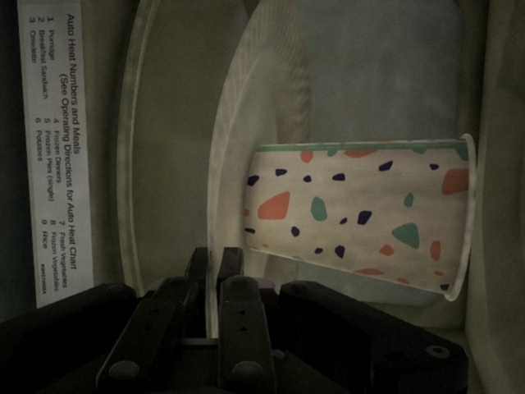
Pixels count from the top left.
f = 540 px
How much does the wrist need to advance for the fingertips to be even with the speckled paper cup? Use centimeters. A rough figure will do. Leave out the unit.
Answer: 5
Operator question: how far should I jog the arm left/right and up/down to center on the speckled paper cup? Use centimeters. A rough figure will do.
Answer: 6 to the right and 1 up
